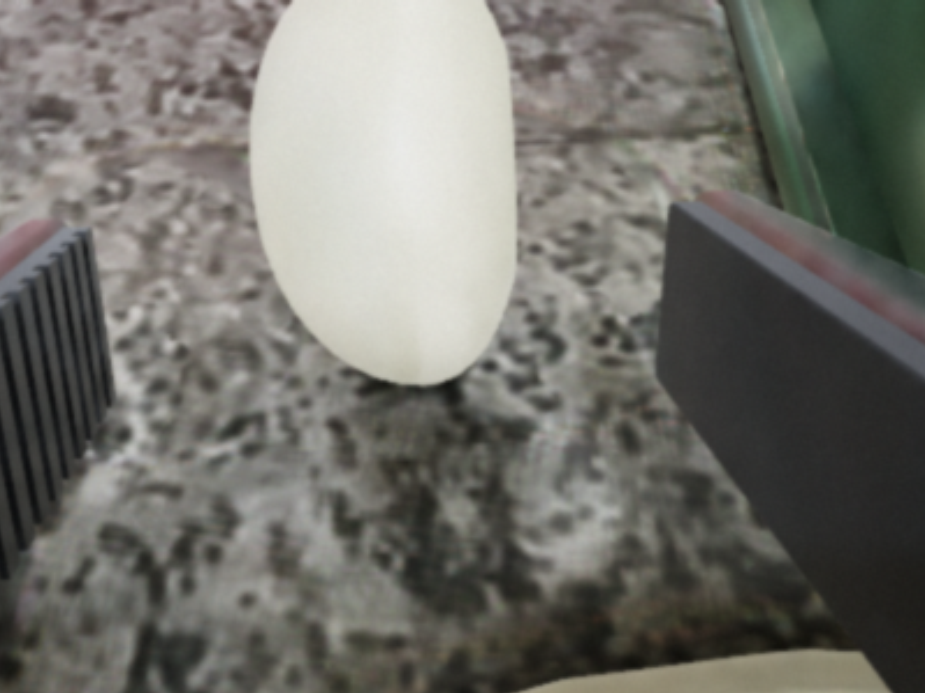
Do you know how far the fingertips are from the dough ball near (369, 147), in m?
It's 0.020m.

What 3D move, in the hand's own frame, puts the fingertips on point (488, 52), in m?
Using the gripper's own axes, the move from the fingertips to point (488, 52) is 0.015m to the right, 0.024m up and 0.028m forward.

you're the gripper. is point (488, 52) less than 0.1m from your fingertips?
yes

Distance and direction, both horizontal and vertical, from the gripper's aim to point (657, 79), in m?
The offset is 0.063m to the right and 0.013m up.

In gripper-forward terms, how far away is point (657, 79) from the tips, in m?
Point (657, 79) is 0.113m ahead.

